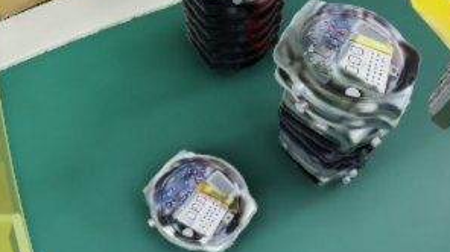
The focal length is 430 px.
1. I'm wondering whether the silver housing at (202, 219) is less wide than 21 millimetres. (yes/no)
no
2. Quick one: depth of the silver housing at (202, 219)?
roughly 186 millimetres
